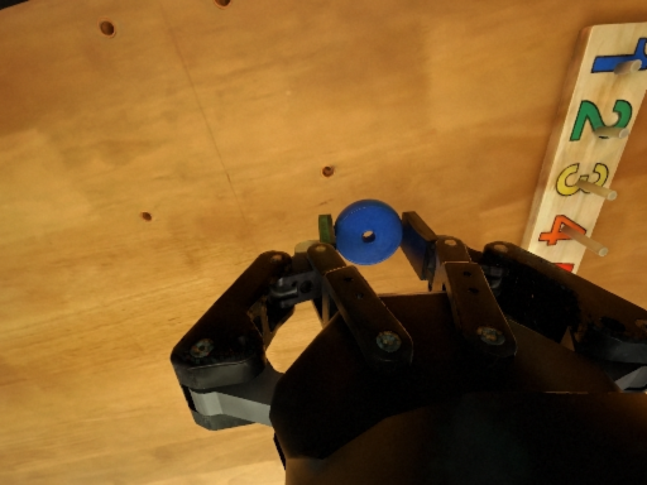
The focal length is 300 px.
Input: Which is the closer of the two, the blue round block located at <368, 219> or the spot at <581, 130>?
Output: The blue round block located at <368, 219>.
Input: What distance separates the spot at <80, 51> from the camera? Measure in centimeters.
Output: 20.1 cm.
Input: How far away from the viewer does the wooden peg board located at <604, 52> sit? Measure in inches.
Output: 8.0 in.
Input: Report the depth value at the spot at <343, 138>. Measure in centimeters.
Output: 23.2 cm.
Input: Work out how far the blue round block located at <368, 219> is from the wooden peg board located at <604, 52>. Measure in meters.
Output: 0.209 m.
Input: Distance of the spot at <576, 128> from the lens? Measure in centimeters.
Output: 22.3 cm.
